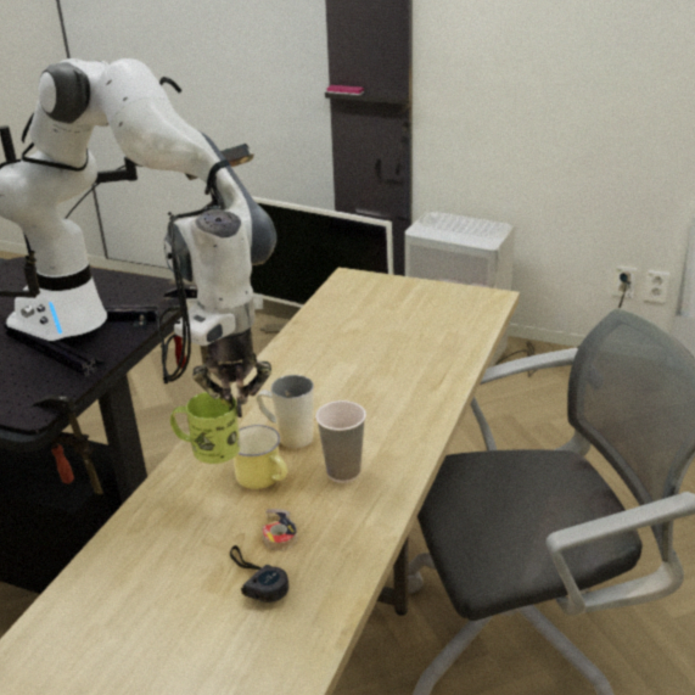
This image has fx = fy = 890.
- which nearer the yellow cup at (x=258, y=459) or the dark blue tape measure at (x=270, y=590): the dark blue tape measure
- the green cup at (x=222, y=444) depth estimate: 1.5 m
